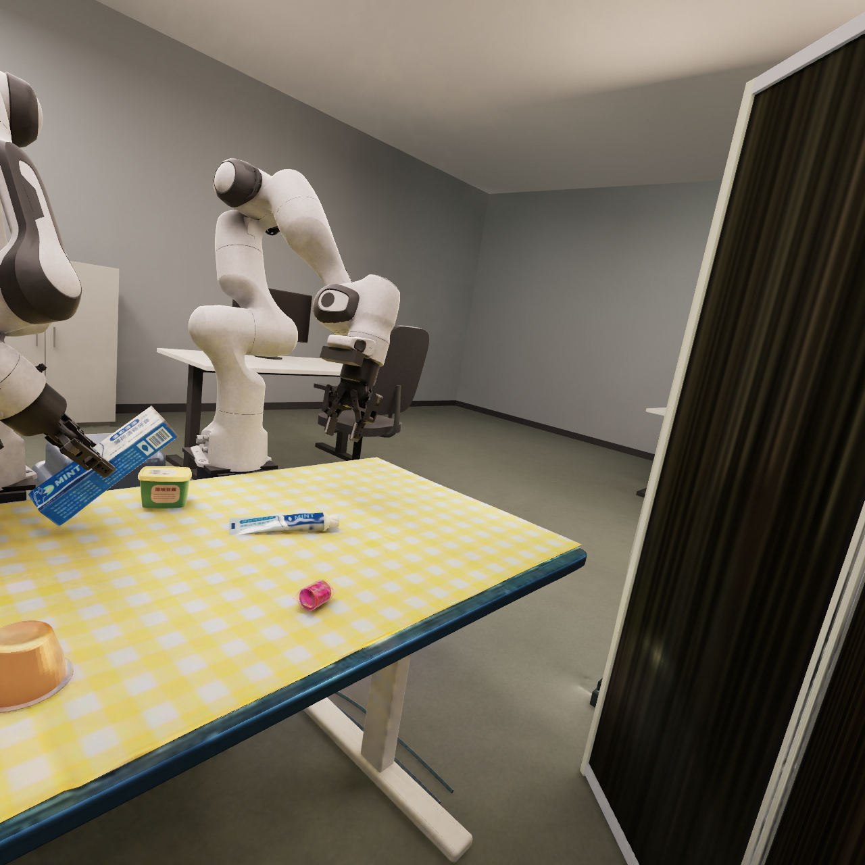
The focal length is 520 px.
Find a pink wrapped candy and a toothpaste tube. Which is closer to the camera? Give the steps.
Pink wrapped candy: pixel (311, 597), depth ≈ 72.7 cm
Toothpaste tube: pixel (265, 524), depth ≈ 96.1 cm
Depths: 72.7 < 96.1
Closer to the camera: pink wrapped candy
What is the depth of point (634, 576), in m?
1.319
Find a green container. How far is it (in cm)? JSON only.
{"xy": [160, 492], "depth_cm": 98.3}
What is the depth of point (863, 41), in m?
0.853
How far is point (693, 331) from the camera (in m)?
1.193
